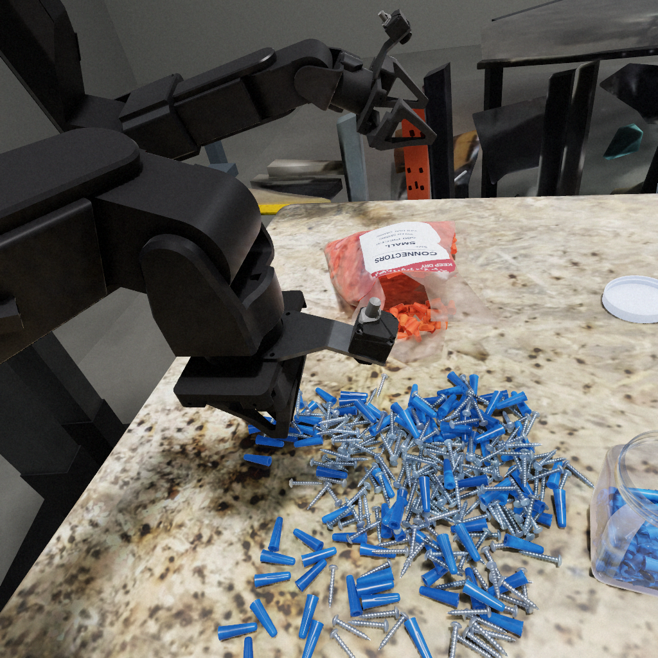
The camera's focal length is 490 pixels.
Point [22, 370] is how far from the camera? 73.5 centimetres
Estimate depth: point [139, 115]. 67.3 centimetres
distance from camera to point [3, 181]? 22.3 centimetres
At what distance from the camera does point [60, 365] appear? 75.2 centimetres
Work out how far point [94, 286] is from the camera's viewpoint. 26.8 centimetres
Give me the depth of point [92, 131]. 26.9 centimetres
